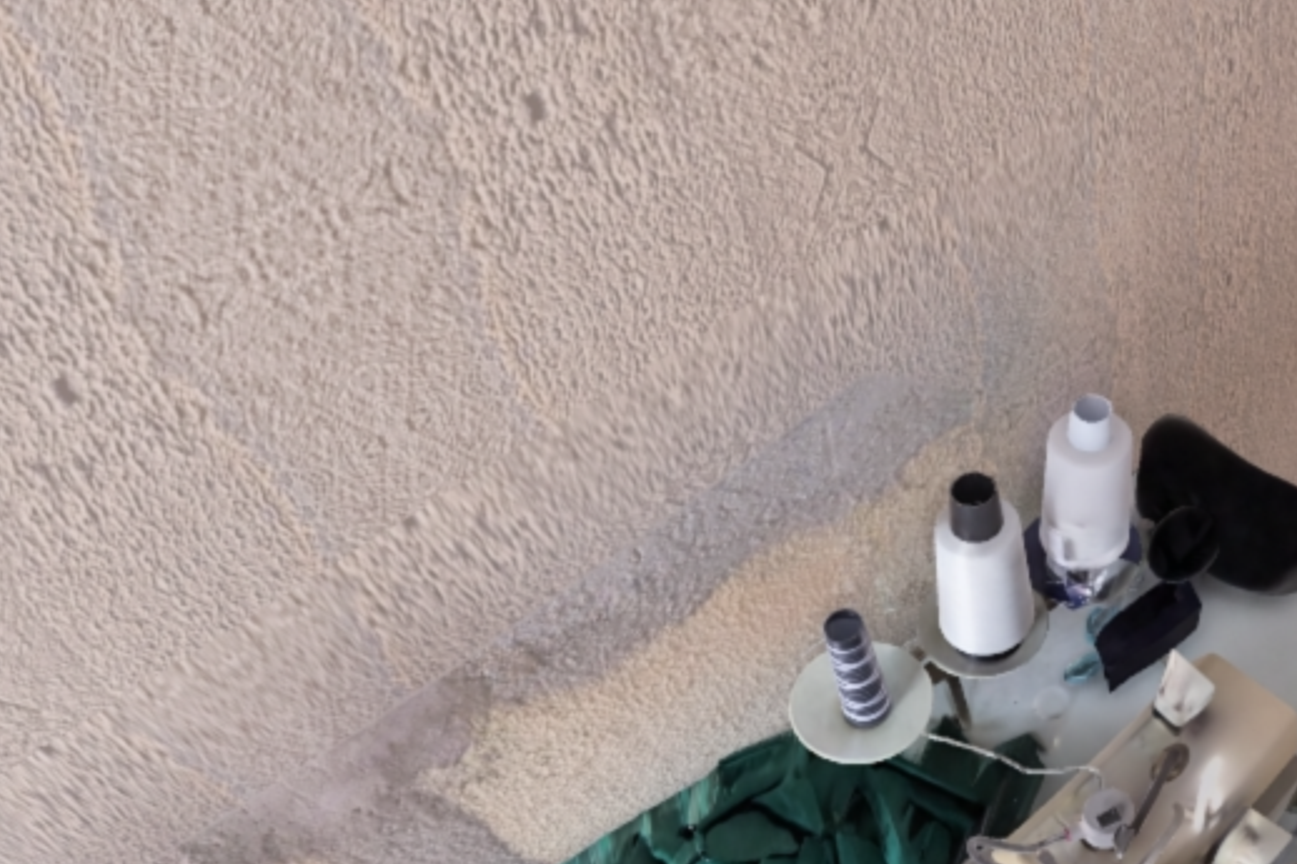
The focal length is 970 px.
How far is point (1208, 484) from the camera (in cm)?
88.5
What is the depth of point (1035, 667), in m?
0.91
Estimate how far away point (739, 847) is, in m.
0.73
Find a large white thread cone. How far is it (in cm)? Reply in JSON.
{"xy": [980, 552], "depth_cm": 70.8}
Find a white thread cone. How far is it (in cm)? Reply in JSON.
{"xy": [1090, 429], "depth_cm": 69.2}
